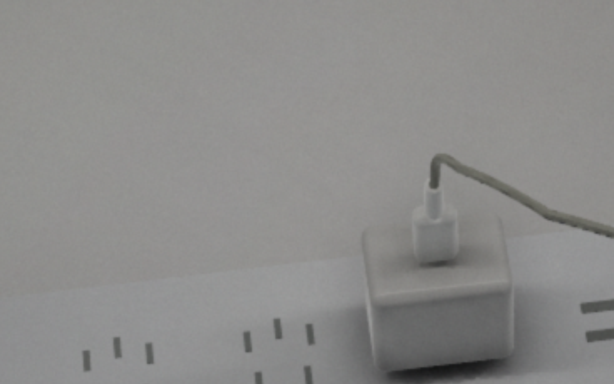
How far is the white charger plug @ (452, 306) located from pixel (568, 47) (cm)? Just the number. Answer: 11.6
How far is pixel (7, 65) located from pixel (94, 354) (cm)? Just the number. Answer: 10.4
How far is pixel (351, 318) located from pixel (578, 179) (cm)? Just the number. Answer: 7.5
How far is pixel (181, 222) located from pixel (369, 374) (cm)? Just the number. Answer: 7.2
